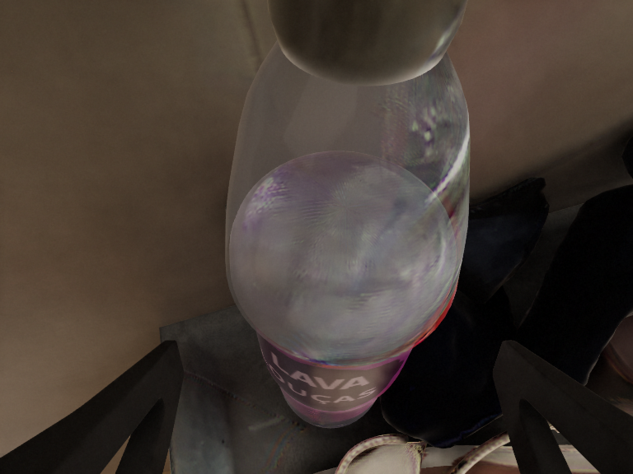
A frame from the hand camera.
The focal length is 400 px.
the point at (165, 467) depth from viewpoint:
1010 mm.
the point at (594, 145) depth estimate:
188 mm.
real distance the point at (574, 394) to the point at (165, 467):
1160 mm.
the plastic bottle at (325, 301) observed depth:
79 mm.
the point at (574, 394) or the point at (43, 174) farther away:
The point at (43, 174).
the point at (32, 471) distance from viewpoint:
62 mm.
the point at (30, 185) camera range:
122 mm.
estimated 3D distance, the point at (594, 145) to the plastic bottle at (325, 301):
177 mm.
